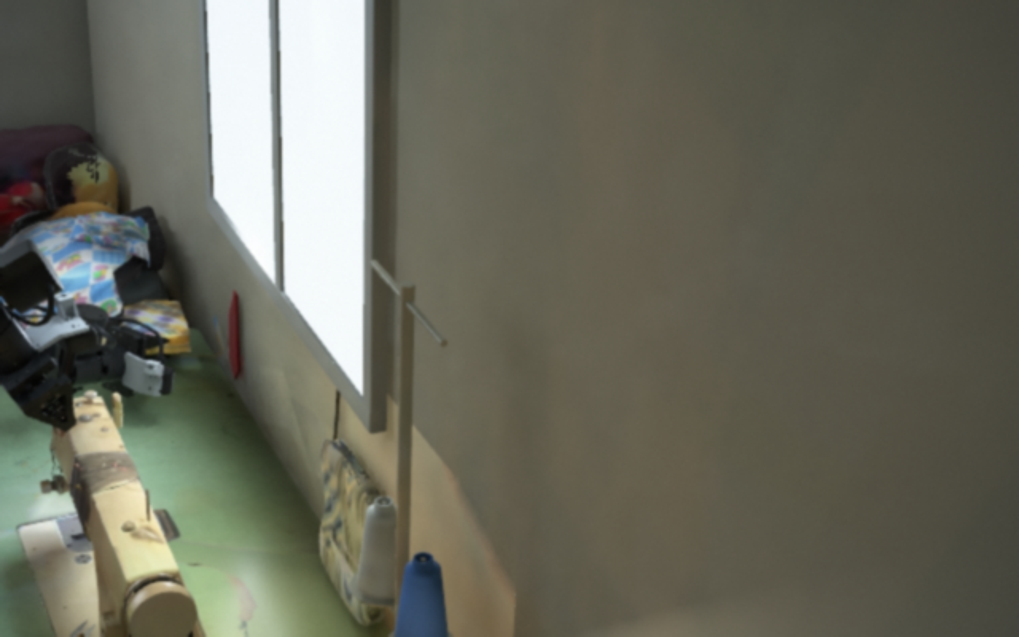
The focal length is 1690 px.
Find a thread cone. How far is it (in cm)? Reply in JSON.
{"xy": [422, 596], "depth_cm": 184.3}
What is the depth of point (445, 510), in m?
2.000
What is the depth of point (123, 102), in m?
3.198
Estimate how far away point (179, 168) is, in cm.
289.1
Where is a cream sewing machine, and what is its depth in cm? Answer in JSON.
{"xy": [102, 554], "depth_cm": 206.8}
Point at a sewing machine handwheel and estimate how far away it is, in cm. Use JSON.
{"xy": [172, 609], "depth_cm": 196.3}
